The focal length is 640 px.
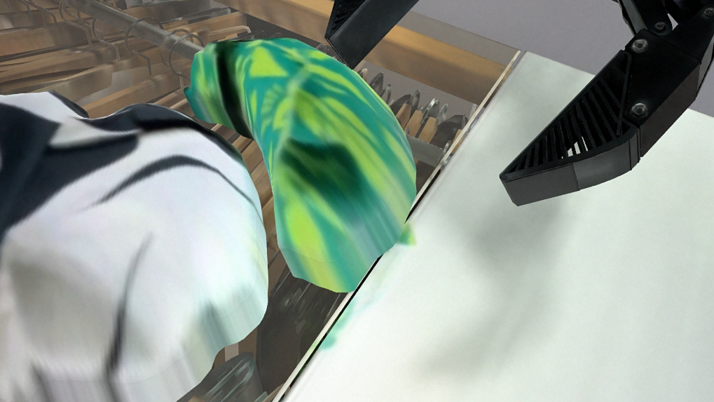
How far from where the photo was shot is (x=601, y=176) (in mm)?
235

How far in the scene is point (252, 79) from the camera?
44.0cm

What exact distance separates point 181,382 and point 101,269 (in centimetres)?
7.2

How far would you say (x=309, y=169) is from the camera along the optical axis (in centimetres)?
39.2

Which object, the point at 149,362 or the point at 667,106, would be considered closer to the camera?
the point at 667,106

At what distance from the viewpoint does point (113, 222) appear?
35.0cm

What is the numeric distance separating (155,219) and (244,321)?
75 millimetres

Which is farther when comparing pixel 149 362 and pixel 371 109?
pixel 371 109

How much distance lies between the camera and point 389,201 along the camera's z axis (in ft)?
1.362

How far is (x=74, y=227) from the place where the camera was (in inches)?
13.61

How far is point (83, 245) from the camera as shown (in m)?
0.340

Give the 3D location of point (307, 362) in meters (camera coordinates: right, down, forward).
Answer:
(-0.042, 0.138, 0.550)

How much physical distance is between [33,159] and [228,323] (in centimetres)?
15.2

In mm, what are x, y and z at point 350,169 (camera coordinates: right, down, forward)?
(-4, -20, 405)

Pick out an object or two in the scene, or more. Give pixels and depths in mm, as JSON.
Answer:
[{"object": "green patterned scarf", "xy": [330, 203], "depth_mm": 389}]

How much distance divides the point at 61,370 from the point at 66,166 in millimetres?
121

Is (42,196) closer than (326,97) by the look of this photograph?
Yes

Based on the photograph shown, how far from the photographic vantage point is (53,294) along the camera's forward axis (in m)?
0.326
